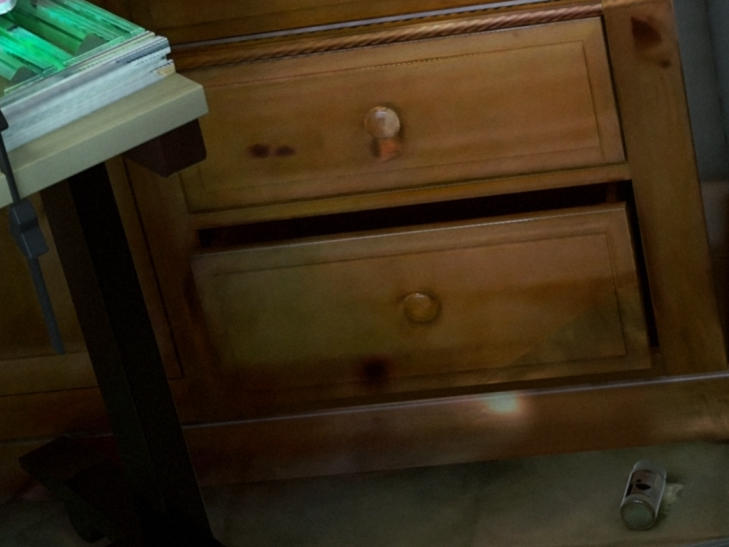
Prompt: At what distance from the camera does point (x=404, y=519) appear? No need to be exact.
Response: ~307 cm

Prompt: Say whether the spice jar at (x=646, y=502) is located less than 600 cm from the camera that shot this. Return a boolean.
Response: true

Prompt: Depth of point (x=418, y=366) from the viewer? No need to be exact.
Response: ~305 cm

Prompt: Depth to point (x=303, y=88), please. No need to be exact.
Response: ~293 cm

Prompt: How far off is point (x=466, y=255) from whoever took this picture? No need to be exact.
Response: ~296 cm

